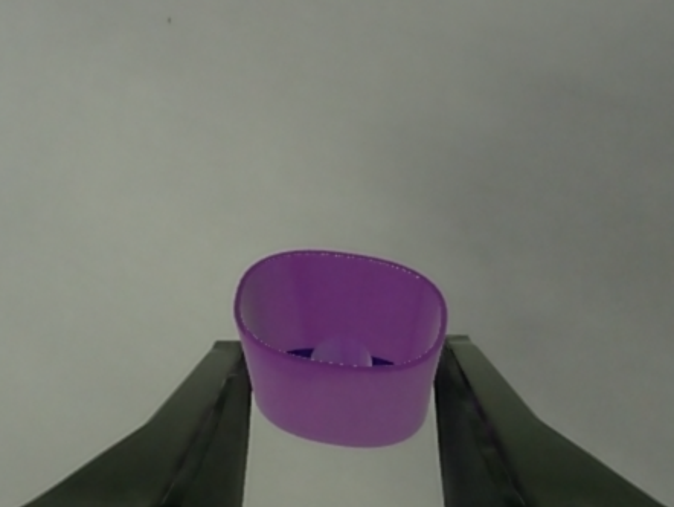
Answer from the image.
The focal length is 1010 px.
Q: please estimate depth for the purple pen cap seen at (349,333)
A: 14.9 cm.
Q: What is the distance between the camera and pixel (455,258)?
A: 20.7 cm.
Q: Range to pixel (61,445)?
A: 29.7 cm.
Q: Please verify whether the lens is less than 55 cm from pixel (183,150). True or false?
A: True.
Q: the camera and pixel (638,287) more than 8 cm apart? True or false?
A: True.
